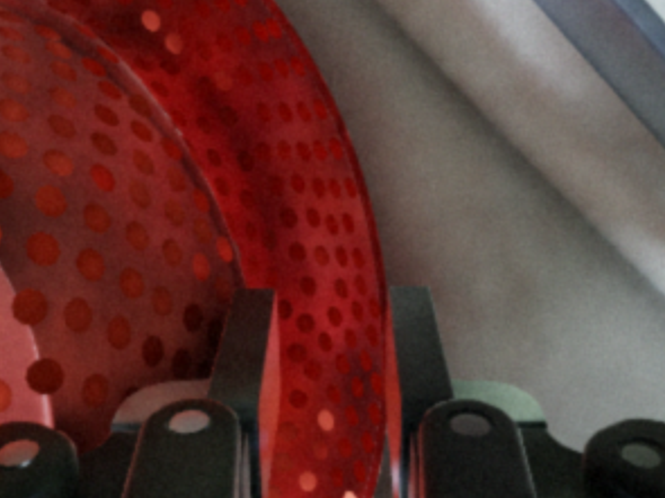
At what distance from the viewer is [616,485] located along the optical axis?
0.279ft

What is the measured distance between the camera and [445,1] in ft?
0.43

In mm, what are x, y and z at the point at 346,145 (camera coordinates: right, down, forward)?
(3, -20, 154)

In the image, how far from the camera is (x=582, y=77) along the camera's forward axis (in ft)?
0.31

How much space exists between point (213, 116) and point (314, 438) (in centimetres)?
7.9

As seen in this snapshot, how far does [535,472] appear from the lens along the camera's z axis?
0.309 feet

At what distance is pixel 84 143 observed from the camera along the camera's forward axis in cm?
12.0

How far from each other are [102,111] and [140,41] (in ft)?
0.19

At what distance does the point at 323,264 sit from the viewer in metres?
0.18

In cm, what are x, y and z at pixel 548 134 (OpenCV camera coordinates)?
(4.0, -2.1, 14.5)

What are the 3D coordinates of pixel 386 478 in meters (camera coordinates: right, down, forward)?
(0.013, 0.055, 0.193)

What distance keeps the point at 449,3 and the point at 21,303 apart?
0.268 ft

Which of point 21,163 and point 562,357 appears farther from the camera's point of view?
point 562,357

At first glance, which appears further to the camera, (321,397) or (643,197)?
(321,397)

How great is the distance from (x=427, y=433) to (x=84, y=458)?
4.1cm

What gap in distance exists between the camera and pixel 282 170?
0.582 ft

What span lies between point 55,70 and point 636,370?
13.7 centimetres

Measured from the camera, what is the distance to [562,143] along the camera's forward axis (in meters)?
0.14

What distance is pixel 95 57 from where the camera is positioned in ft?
0.45

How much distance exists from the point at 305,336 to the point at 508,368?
0.05 m

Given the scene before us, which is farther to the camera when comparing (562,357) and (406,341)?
(562,357)
